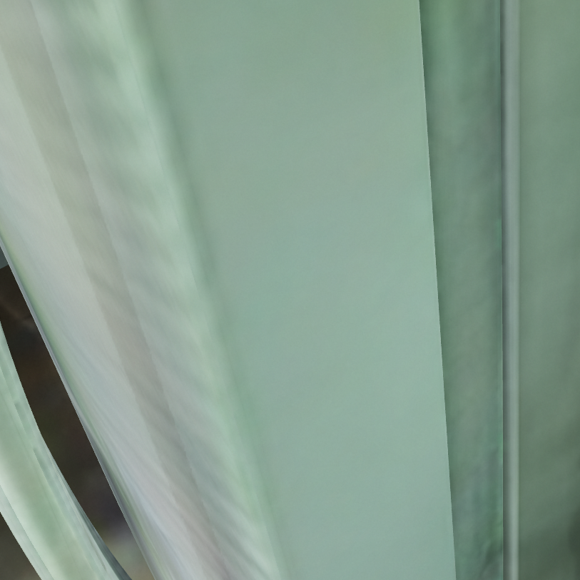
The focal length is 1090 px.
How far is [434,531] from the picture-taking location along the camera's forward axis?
0.892ft

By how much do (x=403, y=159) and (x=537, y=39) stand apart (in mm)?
33

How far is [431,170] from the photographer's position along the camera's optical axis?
202 millimetres

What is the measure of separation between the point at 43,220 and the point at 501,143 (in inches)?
6.74

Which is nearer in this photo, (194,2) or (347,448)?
(194,2)

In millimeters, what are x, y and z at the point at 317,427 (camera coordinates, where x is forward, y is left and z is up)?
(221, -6, -28)

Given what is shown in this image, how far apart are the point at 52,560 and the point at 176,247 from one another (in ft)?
0.42

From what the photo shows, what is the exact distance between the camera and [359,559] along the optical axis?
26.2 centimetres

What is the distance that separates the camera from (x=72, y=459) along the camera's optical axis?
133.5 cm

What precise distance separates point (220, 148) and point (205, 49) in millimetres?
17

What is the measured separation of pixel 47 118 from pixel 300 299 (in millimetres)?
72

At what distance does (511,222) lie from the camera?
220mm

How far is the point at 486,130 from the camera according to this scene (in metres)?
0.20

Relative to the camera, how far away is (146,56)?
15.0 centimetres

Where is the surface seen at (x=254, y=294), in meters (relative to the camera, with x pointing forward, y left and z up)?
(0.189, 0.006, -0.001)

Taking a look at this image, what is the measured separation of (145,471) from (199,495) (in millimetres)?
134

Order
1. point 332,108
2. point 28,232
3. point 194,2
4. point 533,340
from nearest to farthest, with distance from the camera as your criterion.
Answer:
1. point 194,2
2. point 332,108
3. point 533,340
4. point 28,232

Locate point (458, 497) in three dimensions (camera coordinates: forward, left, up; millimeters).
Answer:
(282, -44, -54)

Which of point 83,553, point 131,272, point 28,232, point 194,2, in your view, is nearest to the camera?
point 194,2

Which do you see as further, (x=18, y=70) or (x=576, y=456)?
(x=576, y=456)

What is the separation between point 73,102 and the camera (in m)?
0.19

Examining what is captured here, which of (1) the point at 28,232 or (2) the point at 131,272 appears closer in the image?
(2) the point at 131,272

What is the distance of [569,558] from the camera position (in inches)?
13.14
